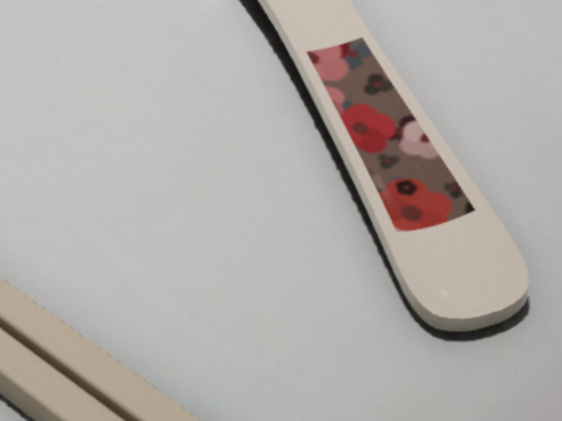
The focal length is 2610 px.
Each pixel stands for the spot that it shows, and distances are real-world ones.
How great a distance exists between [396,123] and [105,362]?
0.223ft

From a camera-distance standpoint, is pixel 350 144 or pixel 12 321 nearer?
pixel 12 321

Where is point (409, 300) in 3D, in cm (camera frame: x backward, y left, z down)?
(-39.7, -2.0, 1.4)

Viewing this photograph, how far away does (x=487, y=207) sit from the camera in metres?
0.406

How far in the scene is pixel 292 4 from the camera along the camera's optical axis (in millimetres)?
437

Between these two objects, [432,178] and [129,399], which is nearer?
[129,399]

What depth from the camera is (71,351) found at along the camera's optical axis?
384 millimetres

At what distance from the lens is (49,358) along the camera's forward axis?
1.262 feet

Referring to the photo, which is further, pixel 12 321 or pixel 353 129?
pixel 353 129

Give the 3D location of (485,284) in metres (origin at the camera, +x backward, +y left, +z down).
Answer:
(-0.399, -0.031, 0.011)

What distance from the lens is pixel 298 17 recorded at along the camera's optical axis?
1.427ft

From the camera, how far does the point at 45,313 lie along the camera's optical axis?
0.389 metres

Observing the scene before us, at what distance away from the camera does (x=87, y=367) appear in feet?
1.251

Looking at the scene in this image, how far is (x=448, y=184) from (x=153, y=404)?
6.5 cm

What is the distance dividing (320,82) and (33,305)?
65 millimetres

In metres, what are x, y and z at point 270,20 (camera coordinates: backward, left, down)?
(-0.438, 0.002, -0.032)

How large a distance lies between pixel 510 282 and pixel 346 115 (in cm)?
4.2

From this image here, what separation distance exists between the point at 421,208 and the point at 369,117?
2.1cm

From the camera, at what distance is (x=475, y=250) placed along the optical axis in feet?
1.321

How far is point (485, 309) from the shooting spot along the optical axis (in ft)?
1.292
